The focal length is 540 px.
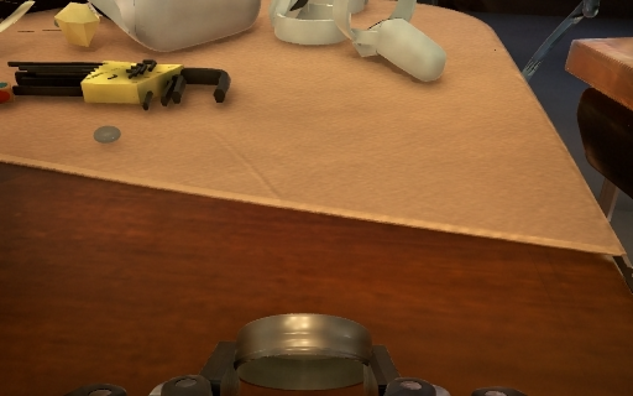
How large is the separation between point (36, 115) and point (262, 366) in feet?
1.16

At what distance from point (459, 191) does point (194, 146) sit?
19.1 centimetres

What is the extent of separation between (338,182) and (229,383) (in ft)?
0.71

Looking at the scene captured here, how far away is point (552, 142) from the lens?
41.4 centimetres

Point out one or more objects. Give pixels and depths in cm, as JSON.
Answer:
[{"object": "pebble", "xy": [113, 136], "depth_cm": 39.0}, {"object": "controller", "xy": [414, 47], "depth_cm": 50.9}, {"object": "decoration", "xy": [74, 31], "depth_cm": 56.1}, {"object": "metal lid", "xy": [329, 364], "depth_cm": 18.5}]

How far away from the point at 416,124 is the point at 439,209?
128mm

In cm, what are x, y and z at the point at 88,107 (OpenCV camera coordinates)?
(-19.3, -7.7, 45.4)

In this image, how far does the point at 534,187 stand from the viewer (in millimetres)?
356

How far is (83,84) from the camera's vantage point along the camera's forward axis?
447mm

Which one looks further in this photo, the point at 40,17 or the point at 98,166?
the point at 40,17

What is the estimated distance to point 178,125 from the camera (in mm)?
426

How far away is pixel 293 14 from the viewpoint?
655mm

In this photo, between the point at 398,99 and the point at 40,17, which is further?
the point at 40,17

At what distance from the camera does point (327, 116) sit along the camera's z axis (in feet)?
1.47

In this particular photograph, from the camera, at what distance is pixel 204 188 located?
13.56 inches

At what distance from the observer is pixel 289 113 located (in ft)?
1.48

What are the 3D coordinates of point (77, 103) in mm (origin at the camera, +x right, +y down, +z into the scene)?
(-205, -81, 460)

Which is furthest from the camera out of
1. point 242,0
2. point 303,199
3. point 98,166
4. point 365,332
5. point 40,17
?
point 40,17
